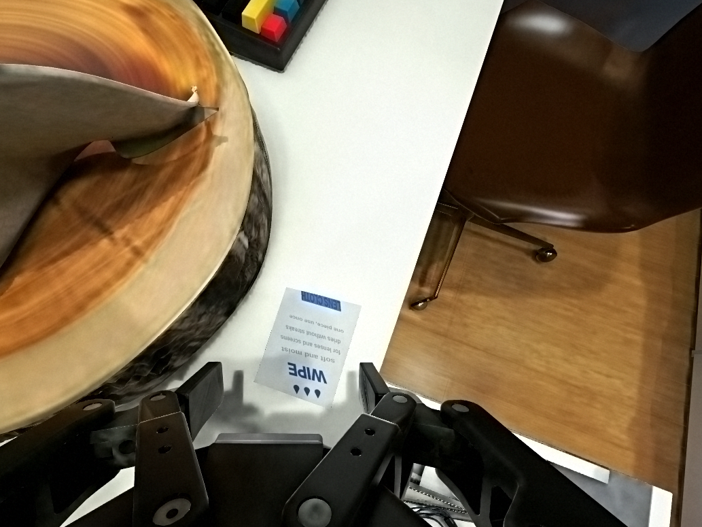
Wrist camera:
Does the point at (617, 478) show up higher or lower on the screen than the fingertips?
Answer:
lower
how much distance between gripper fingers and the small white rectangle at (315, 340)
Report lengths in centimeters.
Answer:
4.7 centimeters
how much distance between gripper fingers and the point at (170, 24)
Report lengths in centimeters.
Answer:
24.8 centimeters
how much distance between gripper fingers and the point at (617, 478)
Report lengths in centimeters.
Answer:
34.0 centimeters
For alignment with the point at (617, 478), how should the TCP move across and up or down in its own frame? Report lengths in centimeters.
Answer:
30.0 centimeters to the right, 13.8 centimeters down
